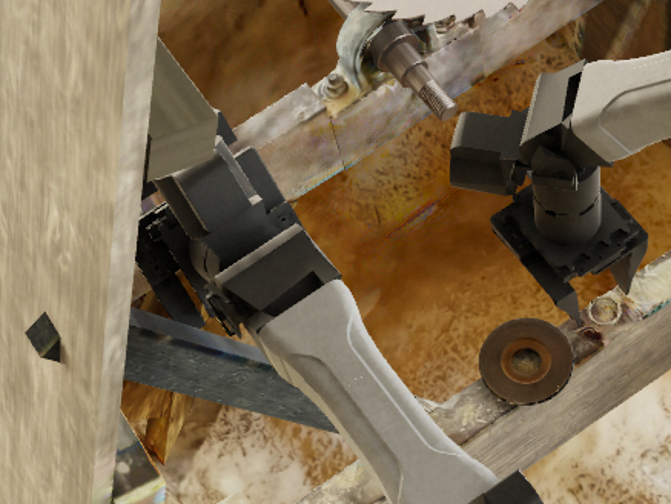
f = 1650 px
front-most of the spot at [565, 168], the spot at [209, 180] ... The spot at [209, 180].
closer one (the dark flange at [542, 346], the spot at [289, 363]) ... The spot at [289, 363].
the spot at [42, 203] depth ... 1.0 m.
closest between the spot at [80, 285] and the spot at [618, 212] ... The spot at [80, 285].
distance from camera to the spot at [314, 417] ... 1.4 m.
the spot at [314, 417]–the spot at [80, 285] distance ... 0.4 m.
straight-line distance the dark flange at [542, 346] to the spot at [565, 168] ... 0.3 m.
